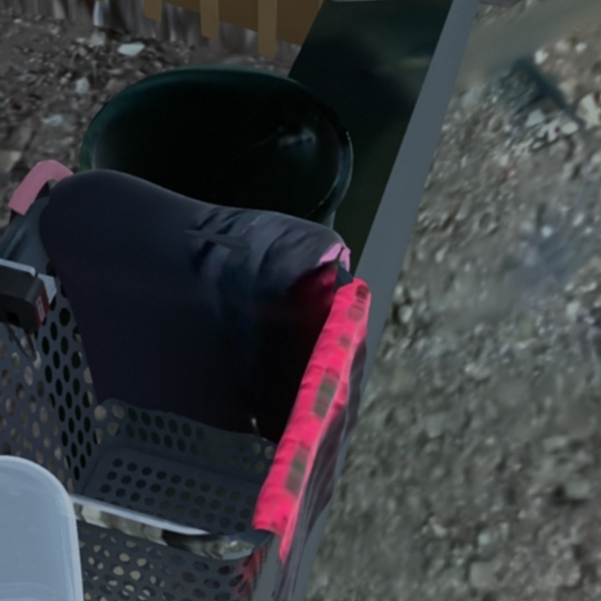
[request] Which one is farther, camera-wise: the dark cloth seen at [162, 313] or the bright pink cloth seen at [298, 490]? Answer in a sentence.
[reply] It's the dark cloth.
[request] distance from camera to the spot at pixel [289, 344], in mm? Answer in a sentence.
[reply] I'd say 1147 millimeters.
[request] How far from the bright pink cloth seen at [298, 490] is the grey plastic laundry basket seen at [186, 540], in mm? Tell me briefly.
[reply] Somewhere around 103 millimeters.
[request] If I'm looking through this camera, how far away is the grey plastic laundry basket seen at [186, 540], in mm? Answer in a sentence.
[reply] The grey plastic laundry basket seen at [186, 540] sits about 872 millimeters away.
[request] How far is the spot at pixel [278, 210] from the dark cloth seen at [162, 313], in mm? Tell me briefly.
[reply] ~495 millimeters
